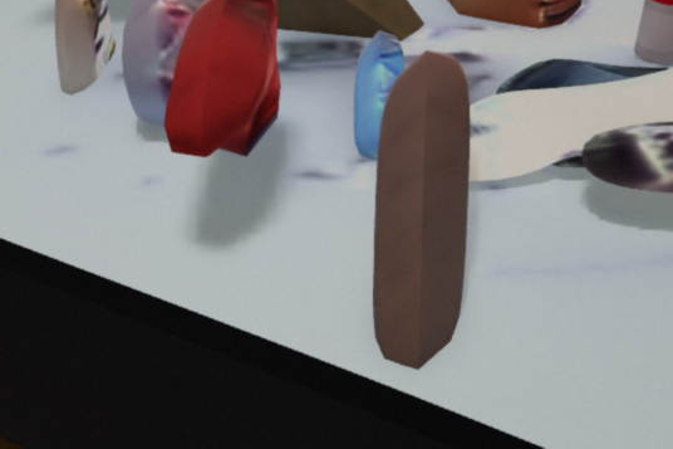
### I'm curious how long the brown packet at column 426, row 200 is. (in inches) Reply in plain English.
7.0 in or so.

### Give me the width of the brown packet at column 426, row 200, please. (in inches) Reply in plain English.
Probably around 2.0 in.

